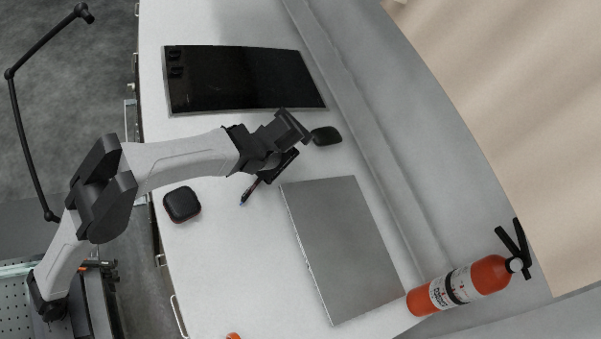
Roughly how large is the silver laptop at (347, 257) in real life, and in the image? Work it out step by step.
Real span ≈ 35.3 cm
Opposite edges: (316, 179), (369, 312)
Span in the image = √((369 - 316)² + (312 - 179)²) = 143 px
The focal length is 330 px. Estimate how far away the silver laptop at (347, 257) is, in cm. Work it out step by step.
Depth = focal length × real span / span in the image = 330 × 35.3 / 143 = 81.5 cm
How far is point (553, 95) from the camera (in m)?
0.260
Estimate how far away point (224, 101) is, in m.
0.816
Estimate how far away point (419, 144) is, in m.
0.842
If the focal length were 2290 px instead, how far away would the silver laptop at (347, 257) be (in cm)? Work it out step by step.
Depth = focal length × real span / span in the image = 2290 × 35.3 / 143 = 565.3 cm
